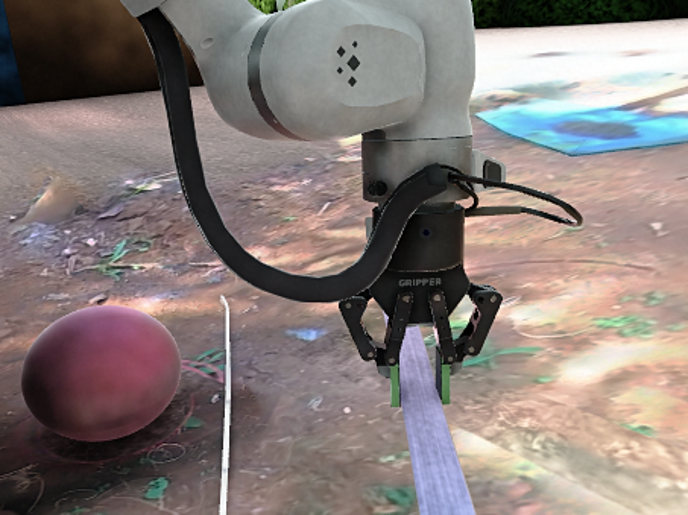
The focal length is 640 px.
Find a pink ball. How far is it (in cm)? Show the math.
Position in the image: (91, 371)
Opposite edges: (21, 373), (180, 373)
Apparent span = 180 - 21 = 159 px
Real span ≈ 18.7 cm
Distance = focal length · real span / apparent span = 640 · 18.7 / 159 = 75.3 cm
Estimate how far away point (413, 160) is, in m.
0.475
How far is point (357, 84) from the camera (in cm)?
41.8
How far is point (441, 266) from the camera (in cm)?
50.3
